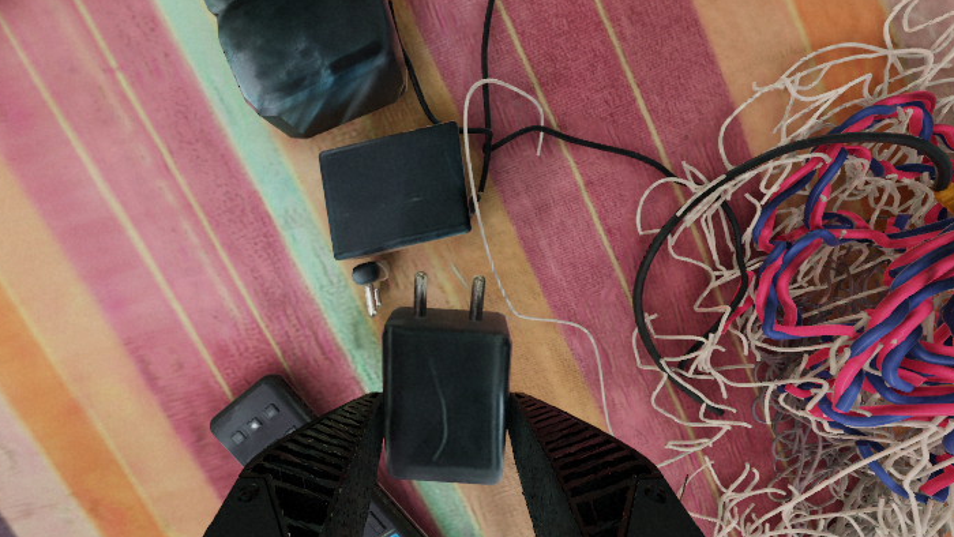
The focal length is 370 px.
Question: From the wrist cam's point of view, where is the thin black cord at (499, 143) relative to the gripper's aim, horizontally and vertically, in cm? No need to be exact.
Answer: right by 3 cm, then up by 9 cm

Question: How far must the arm move sideways so the gripper is aligned with the glossy black power adapter at (335, 52), in cm? No need to be exact.
Answer: left by 4 cm

Question: Does pointing the jaws straight at the black cable at (947, 196) require an upward or a downward shift in the gripper camera image?
Answer: up

Question: How far left/right must the TCP travel to sit in line with the black cable at (947, 196), in cm? No need to be exact.
Answer: right by 22 cm

Question: Are the gripper and the black power adapter at (406, 177) aligned to within 3.3 cm? (Y/N)
Answer: N

Question: Depth to the black cable at (947, 196), please. (in cm) No need to be exact.
Answer: about 16 cm

Question: How far should the end effector advance along its axis to be level with the glossy black power adapter at (335, 52), in cm? No need to be exact.
Answer: about 5 cm

